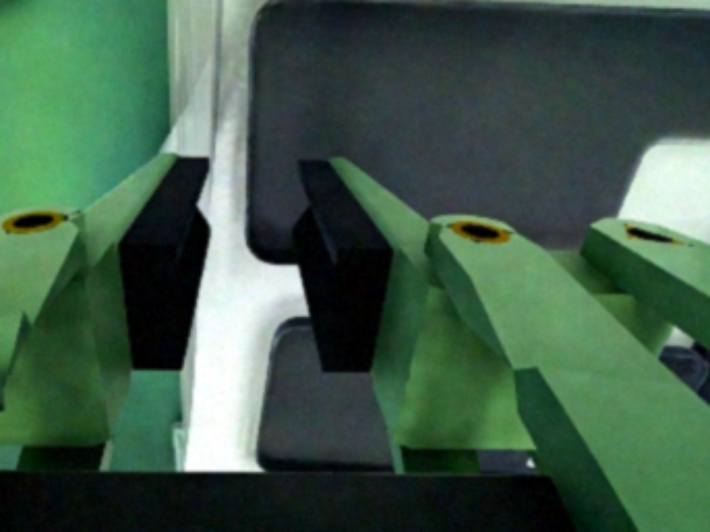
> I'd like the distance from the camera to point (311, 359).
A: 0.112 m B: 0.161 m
B
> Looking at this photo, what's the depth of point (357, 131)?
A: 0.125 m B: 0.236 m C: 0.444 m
A
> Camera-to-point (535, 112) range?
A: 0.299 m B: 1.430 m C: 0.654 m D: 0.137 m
D
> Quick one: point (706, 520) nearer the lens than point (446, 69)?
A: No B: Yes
B
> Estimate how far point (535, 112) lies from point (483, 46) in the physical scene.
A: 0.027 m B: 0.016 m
A
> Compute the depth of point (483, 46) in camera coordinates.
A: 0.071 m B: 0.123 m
B
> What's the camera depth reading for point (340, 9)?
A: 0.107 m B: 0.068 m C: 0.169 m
A
